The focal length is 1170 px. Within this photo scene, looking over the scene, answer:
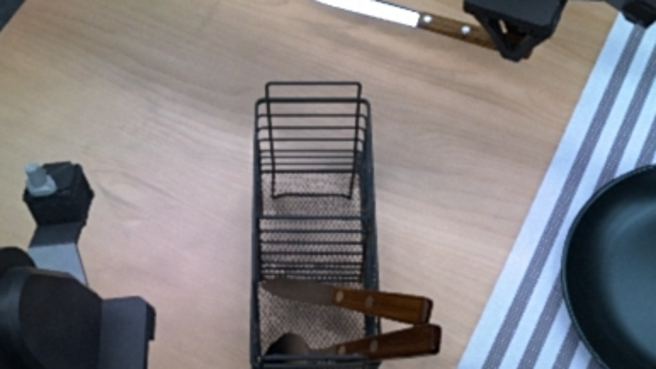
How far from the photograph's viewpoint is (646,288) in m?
0.88

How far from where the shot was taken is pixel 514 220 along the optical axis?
3.015 feet

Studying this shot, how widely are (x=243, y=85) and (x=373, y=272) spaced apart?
27.0 centimetres

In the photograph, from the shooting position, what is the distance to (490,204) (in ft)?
3.04

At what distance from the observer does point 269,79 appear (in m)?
0.99

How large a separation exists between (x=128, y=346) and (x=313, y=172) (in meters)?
0.37

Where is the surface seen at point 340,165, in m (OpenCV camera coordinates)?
(0.010, -0.015, 0.945)

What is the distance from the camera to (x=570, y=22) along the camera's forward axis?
1.02m

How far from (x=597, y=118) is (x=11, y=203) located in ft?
1.57

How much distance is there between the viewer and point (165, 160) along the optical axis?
0.95m

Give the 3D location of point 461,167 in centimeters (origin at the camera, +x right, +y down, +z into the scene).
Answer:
(10.7, -1.4, 94.3)

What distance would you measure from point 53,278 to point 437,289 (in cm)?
43.8

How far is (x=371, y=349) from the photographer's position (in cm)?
71.5

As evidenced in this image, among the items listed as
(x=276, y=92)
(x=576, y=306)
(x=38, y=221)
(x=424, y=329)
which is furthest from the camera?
(x=276, y=92)

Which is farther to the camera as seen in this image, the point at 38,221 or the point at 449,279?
the point at 449,279

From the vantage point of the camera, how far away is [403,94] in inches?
38.55

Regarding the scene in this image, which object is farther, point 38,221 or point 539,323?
point 539,323
